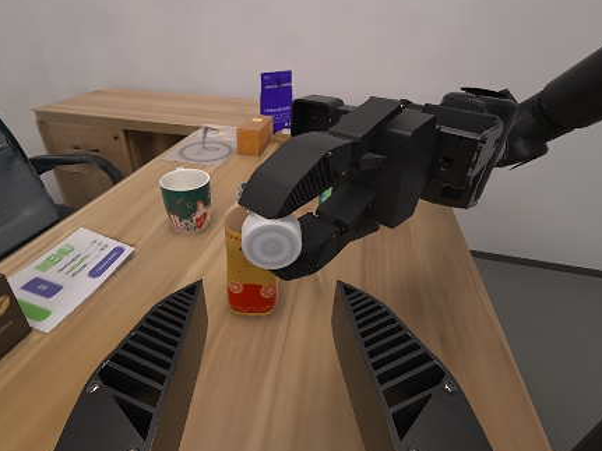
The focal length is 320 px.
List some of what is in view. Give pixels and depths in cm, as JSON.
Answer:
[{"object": "white printed sheet", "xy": [76, 270], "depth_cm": 48.2}, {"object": "green patterned mug", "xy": [183, 212], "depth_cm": 54.9}, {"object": "light grey printed sheet", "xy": [210, 148], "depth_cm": 92.1}]

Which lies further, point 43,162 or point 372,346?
point 43,162

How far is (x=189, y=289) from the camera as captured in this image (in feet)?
0.39

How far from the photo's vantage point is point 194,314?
112 millimetres

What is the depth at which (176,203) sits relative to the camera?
0.54m

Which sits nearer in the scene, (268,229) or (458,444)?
(458,444)

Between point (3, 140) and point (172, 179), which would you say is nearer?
point (172, 179)

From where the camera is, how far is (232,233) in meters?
0.37

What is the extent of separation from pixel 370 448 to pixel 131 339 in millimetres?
78

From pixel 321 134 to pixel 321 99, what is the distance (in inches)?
5.75

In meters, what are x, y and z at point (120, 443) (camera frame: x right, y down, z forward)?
(-0.043, 0.051, 0.077)

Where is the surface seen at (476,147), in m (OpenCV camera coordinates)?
(0.126, -0.059, 0.244)

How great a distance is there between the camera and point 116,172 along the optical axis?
115.4 centimetres

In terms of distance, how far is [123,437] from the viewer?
0.257 ft

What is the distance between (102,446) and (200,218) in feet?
1.71

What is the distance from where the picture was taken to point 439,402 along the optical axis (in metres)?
0.09

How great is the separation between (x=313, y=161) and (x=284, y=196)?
0.080ft

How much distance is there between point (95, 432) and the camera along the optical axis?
0.08 m
